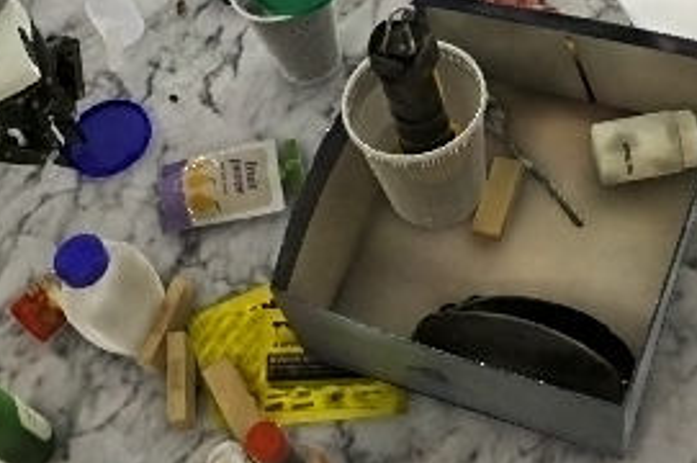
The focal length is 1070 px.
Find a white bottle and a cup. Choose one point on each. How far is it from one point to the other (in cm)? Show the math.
White bottle: pixel (111, 317), depth ≈ 83.8 cm
Cup: pixel (304, 57), depth ≈ 100.4 cm
Difference in the image plane ≈ 25.1 cm
Depth difference = 100.4 - 83.8 = 16.6 cm
Straight-line distance = √(difference in the image plane² + depth difference²) = √(25.1² + 16.6²) = 30.1 cm
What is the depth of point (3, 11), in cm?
80.5
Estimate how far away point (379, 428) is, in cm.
83.8
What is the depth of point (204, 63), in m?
1.088
